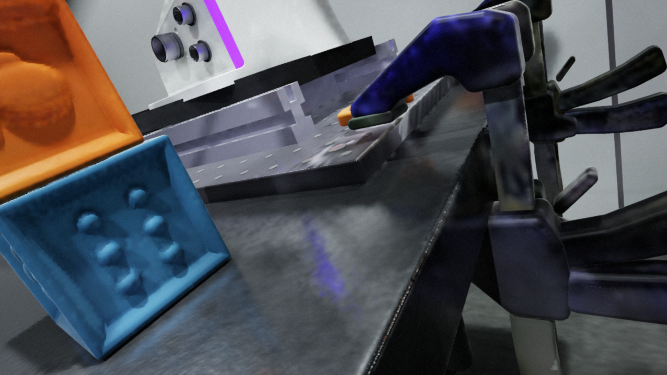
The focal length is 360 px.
How much distance separates the camera from the point at column 191, row 18? Reply in plain English.

The point at column 191, row 18 sits about 296 mm away.

Of the two, the point at column 237, row 248 and the point at column 200, row 292, which one is farther back? Reply in plain English.

I'd go with the point at column 237, row 248.

does the camera sit more than 2000 mm from the point at column 631, row 195
True or false?

false

From where this photo was taken, how far away is the point at column 154, row 341? Reply in plain English.

I'd say 113 mm.

Which is closer to where the photo was taken from, the point at column 608, row 223 or the point at column 3, row 178? Reply in plain English.

Should be the point at column 3, row 178.

how far away is the point at column 237, row 248 from the point at column 154, row 341
Reply in plain English.

Close to 50 mm.

